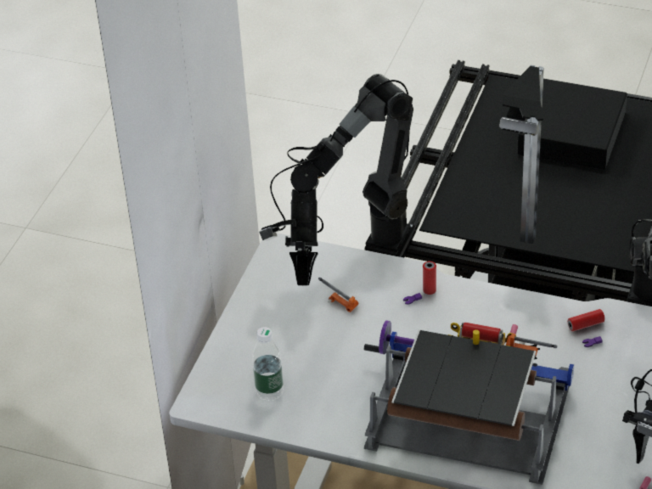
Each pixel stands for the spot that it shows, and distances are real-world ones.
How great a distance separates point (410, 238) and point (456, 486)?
774 mm

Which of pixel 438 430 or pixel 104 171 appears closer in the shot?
pixel 438 430

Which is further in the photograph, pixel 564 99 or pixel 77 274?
pixel 77 274

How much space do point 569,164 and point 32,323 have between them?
162.0cm

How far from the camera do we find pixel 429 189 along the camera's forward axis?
13.901 feet

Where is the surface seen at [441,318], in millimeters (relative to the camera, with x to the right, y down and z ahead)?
(252, 162, 3849)

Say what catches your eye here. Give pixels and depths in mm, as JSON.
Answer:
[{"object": "roller", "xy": [428, 269], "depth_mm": 3855}, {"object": "orange mechanical component", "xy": [333, 298], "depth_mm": 3893}, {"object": "clear water bottle", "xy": [265, 371], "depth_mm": 3623}, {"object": "wheel", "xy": [385, 334], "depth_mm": 3683}]

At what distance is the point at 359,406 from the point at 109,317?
4.836 feet

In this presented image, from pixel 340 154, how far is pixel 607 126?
2.778ft

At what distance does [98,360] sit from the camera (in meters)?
4.85

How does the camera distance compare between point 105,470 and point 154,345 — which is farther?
point 105,470

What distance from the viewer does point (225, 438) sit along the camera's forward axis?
4.26 metres

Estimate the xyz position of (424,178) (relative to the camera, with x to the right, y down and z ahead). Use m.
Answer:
(0.300, -0.200, 5.360)

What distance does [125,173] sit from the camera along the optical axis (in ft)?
10.63

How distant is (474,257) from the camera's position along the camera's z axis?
13.418ft

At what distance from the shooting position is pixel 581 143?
13.981ft

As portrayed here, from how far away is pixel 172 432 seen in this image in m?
3.78

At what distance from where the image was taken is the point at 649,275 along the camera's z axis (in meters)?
3.51
